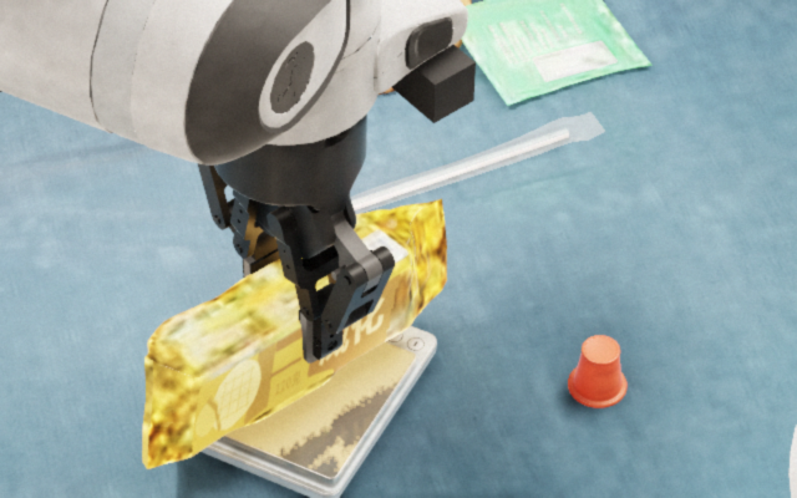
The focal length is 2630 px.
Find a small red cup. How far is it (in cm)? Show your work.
Location: (605, 380)
Edges: (588, 338), (602, 408)
Size in the image = √((602 - 588)² + (408 - 338)²) = 71 px
Physical size ≈ 3.8 cm
Distance = focal length × physical size / size in the image = 2630 × 3.8 / 71 = 140.8 cm
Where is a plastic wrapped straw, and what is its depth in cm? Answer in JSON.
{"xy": [558, 137], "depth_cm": 153.4}
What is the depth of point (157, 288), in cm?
145.5
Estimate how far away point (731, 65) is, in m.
1.585
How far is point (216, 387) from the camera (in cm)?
130.4
